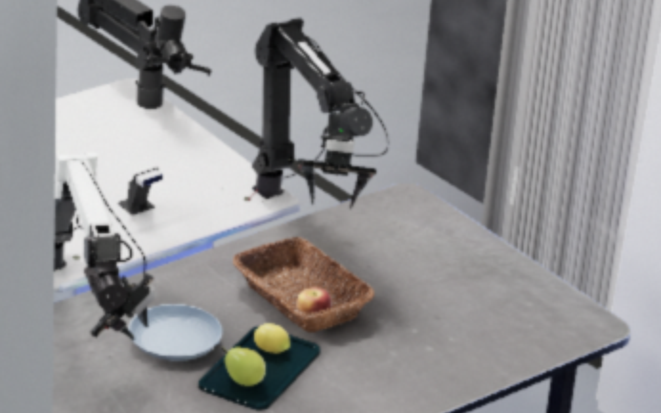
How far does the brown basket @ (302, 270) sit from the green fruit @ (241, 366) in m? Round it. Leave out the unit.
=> 0.5
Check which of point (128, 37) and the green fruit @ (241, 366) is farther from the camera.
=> point (128, 37)
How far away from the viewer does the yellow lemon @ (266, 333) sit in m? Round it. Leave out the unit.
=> 4.5
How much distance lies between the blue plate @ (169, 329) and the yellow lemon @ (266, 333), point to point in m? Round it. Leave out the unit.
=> 0.2
